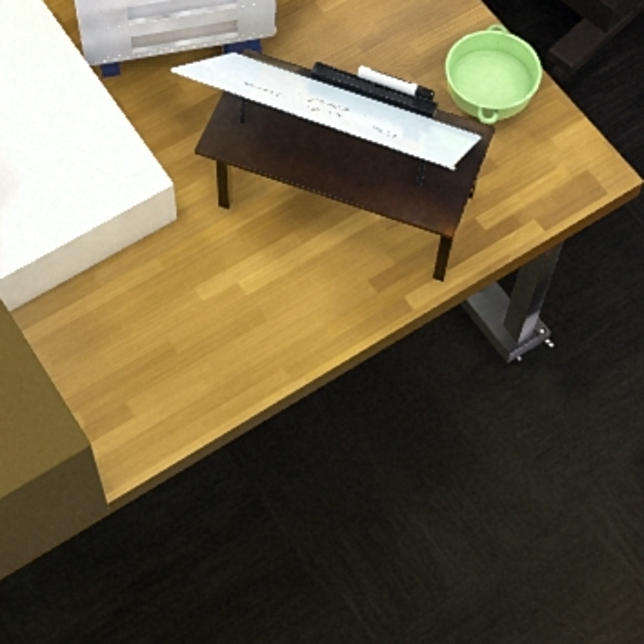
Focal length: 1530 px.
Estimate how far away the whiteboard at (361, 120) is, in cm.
219.0
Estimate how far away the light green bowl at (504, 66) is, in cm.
258.3
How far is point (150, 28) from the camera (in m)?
2.492
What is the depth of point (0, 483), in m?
1.962
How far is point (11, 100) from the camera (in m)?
2.447
